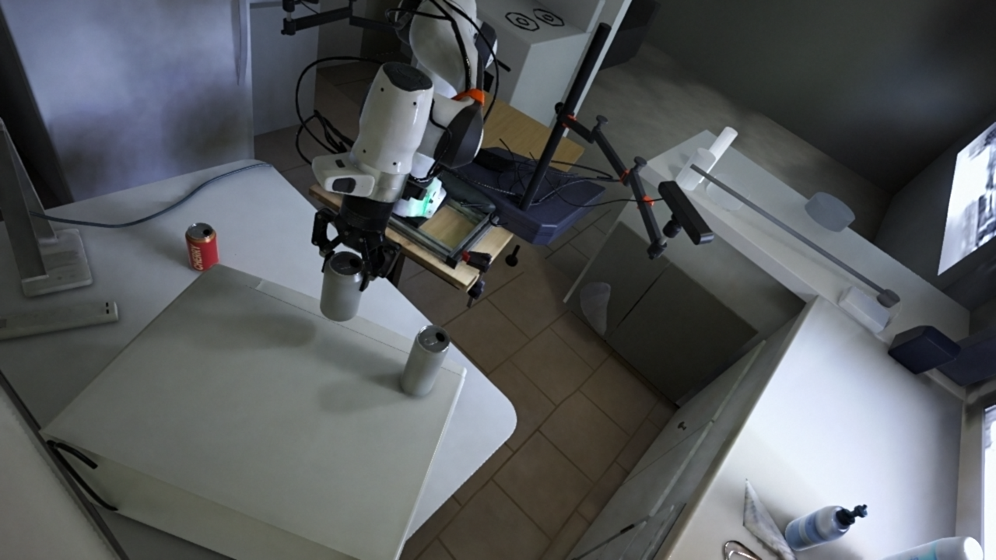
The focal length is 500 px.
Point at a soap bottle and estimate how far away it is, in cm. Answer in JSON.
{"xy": [835, 526], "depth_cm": 97.5}
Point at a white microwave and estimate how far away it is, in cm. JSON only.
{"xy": [174, 432], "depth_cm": 73.2}
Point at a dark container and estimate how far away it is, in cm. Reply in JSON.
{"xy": [920, 347], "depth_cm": 155.2}
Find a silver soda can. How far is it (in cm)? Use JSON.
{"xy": [346, 271], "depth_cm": 79.7}
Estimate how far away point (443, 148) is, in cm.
74.4
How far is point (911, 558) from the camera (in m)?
0.971
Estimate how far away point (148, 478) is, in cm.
70.1
